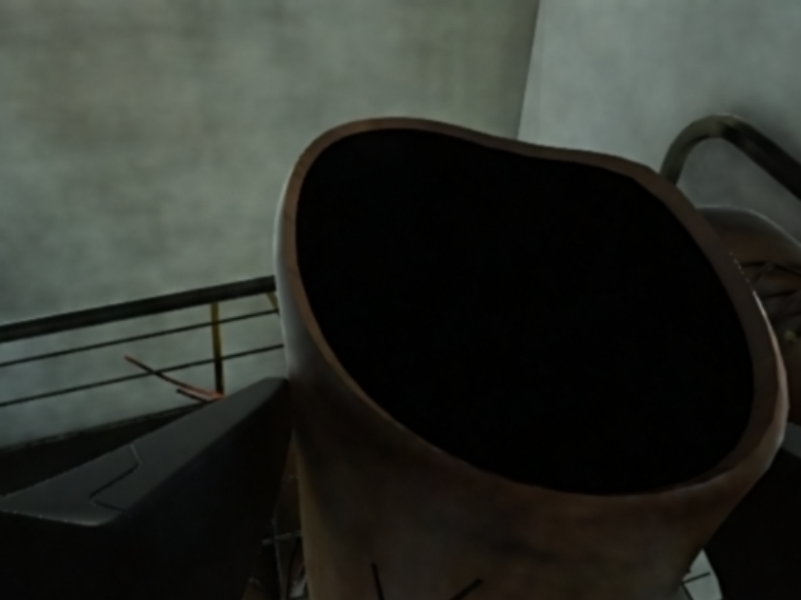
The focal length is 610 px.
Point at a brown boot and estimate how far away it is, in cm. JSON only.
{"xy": [463, 401], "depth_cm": 26.4}
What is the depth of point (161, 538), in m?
0.066
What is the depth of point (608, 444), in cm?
12.9
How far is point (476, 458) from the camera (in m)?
0.244
